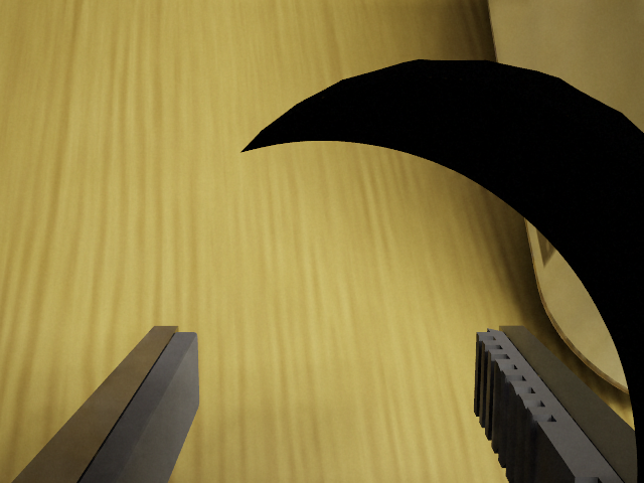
<question>can u tell if the spot at (x=166, y=125) is left or right of gripper</question>
<answer>left</answer>
<question>How far is the spot at (x=40, y=116) from where the fingertips are in inches?</question>
<answer>~6.3 inches</answer>
<question>Is the arm lined up on the spot at (x=464, y=40), give or take 2 inches?</question>
<answer>nope</answer>
<question>In gripper-forward terms, how far away is the spot at (x=464, y=40) from the tips in inches?</question>
<answer>~6.9 inches</answer>
<question>Would the hand remain short of the spot at (x=166, y=125) following a 10 inches forward move along its axis?</question>
<answer>nope</answer>
